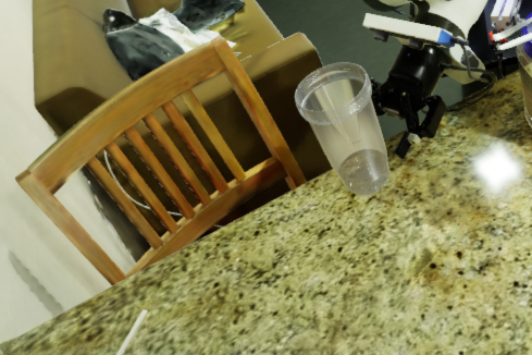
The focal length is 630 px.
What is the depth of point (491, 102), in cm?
100.1
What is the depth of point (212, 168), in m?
1.375
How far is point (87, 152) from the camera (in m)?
1.196
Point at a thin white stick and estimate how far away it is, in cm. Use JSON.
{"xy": [141, 316], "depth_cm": 89.4}
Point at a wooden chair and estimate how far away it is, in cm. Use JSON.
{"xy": [87, 143], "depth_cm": 119.3}
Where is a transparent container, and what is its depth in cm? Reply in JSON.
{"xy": [342, 133], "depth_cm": 83.2}
